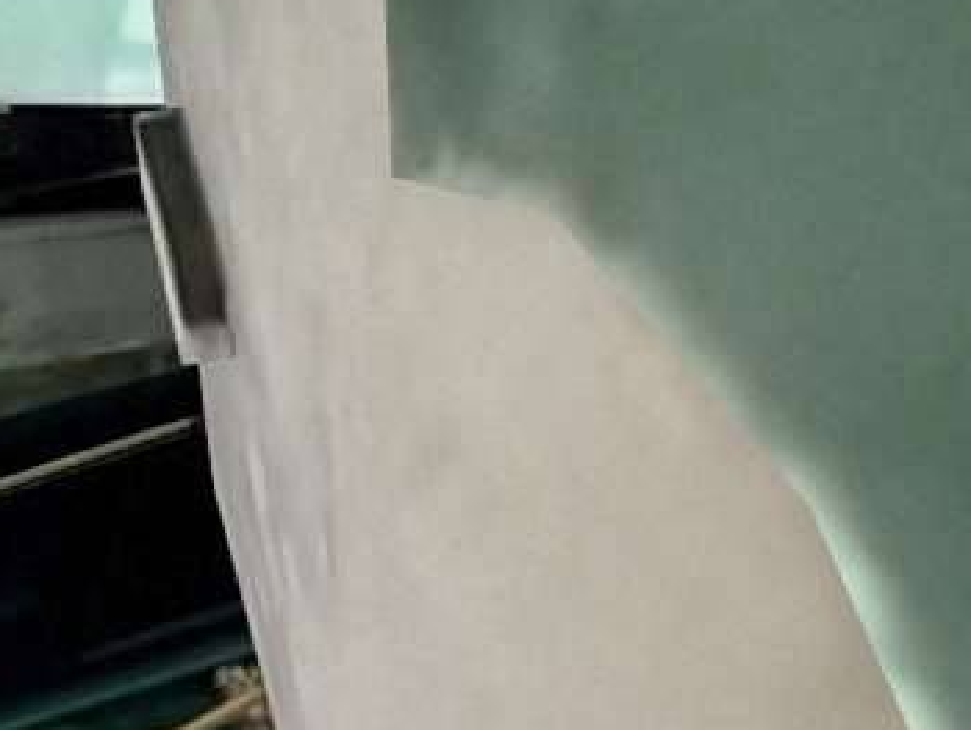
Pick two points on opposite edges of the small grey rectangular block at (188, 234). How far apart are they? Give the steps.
Actual size ≈ 3.2 cm
Edges: (155, 242), (213, 229)
Size in the image = √((213 - 155)² + (242 - 229)²) = 59 px
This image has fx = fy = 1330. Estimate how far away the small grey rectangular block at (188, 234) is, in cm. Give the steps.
Depth = focal length × actual size / size in the image = 1330 × 3.2 / 59 = 72.1 cm
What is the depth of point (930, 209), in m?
0.108
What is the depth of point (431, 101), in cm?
24.7
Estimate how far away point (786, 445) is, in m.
0.138
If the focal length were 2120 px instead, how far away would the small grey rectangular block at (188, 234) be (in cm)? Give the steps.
Depth = focal length × actual size / size in the image = 2120 × 3.2 / 59 = 115.0 cm
